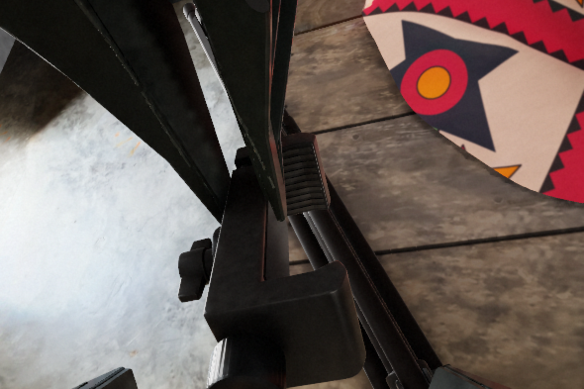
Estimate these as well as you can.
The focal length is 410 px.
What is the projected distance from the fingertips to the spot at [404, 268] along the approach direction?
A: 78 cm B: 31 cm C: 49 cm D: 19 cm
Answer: D
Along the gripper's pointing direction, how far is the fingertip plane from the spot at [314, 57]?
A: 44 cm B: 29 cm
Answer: A
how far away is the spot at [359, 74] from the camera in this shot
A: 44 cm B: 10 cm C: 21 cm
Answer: A
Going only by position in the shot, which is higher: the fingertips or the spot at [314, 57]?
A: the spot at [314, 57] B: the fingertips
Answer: A
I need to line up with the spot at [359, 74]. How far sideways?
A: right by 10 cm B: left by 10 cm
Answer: A
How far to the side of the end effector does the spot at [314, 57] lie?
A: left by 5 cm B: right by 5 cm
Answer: B
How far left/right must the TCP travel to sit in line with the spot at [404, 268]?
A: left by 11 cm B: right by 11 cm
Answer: B
